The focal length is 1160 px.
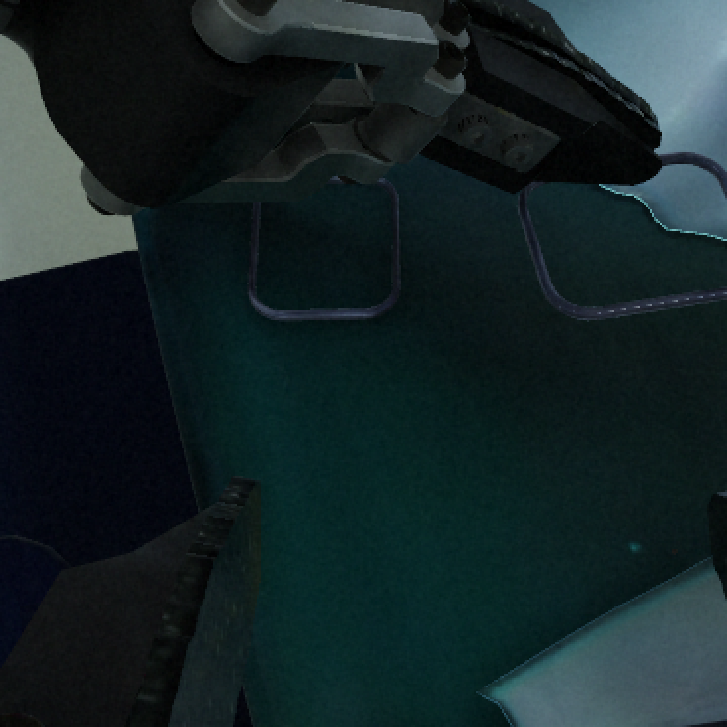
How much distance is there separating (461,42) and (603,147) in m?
0.045

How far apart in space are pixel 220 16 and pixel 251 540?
62 millimetres

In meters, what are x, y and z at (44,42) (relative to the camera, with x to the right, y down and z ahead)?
(-0.041, -0.041, 0.150)

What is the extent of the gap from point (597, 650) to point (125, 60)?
13.4 centimetres

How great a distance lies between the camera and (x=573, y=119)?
0.204m

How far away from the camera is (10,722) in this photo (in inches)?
2.76

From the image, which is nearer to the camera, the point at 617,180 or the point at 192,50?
the point at 192,50

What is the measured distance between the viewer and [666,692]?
0.208 m

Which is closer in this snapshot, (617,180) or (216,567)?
(216,567)

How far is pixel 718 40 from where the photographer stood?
316 mm

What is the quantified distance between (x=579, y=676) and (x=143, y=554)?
0.416 feet

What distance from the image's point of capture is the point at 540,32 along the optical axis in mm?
207

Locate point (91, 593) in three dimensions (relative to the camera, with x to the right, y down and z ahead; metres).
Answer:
(-0.023, 0.019, 0.096)

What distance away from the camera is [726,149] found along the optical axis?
0.296m

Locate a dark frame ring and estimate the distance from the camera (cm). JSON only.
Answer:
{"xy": [643, 307], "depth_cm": 21.8}

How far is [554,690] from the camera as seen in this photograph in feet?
0.683

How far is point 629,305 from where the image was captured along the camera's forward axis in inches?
8.58
